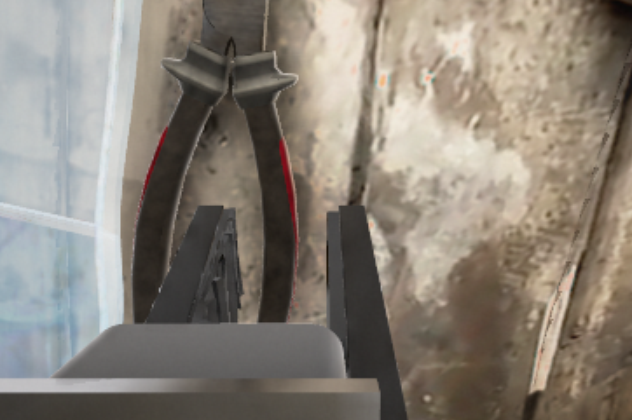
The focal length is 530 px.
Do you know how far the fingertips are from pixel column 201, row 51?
0.064 m
